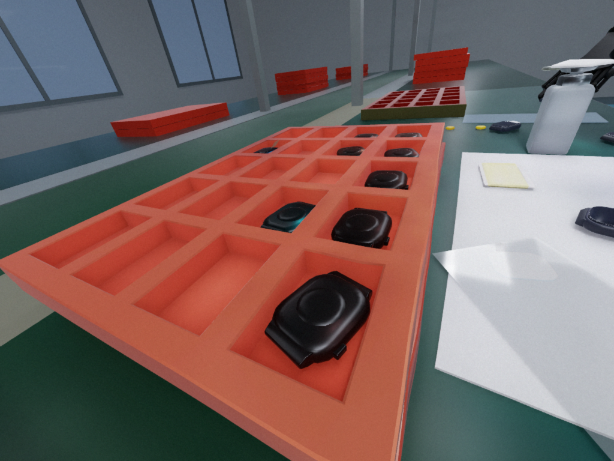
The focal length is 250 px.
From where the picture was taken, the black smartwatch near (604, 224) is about 9 inches away.
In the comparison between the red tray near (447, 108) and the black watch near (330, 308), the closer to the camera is the black watch.
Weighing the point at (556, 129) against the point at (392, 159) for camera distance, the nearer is the point at (392, 159).
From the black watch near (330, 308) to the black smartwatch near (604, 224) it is 11 inches.
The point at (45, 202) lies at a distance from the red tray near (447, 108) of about 38 inches.
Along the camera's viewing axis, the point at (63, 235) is 8 inches out.
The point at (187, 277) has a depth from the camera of 6 inches.
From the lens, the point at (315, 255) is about 6 inches away.
